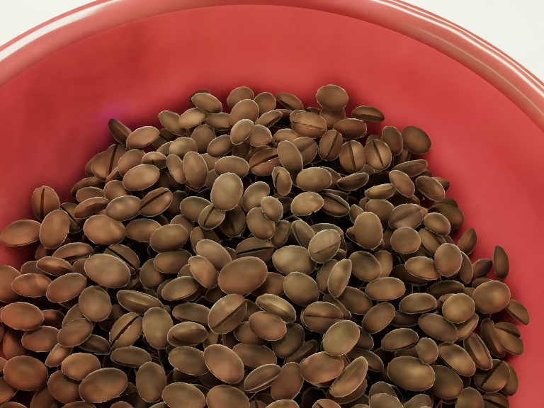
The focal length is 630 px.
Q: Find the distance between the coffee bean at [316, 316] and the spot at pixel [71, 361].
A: 5.7 cm
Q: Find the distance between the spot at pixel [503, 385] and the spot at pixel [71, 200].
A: 12.0 cm
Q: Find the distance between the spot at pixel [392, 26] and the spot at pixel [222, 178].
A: 5.7 cm
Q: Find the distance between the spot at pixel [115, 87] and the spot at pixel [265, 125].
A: 4.2 cm
